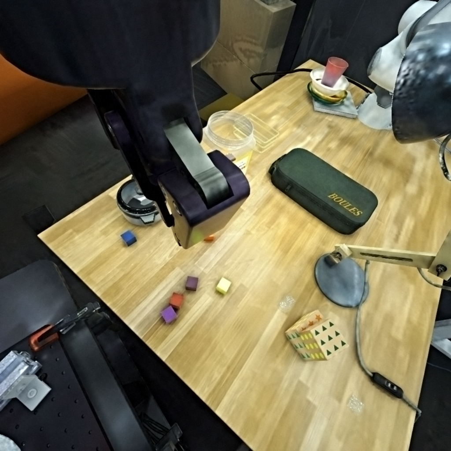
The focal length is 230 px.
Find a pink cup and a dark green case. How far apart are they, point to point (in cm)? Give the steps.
Pink cup: at (338, 65), depth ≈ 100.7 cm
Dark green case: at (352, 198), depth ≈ 68.2 cm
Difference across the image ≈ 63.1 cm
Depth difference = 100.7 - 68.2 = 32.5 cm
Total distance = sqrt(difference across the image^2 + depth difference^2) = sqrt(63.1^2 + 32.5^2) = 71.0 cm
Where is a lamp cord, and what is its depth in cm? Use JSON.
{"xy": [363, 367], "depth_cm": 50.7}
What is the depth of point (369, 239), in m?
0.704
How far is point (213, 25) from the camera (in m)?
0.073
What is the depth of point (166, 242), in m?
0.604
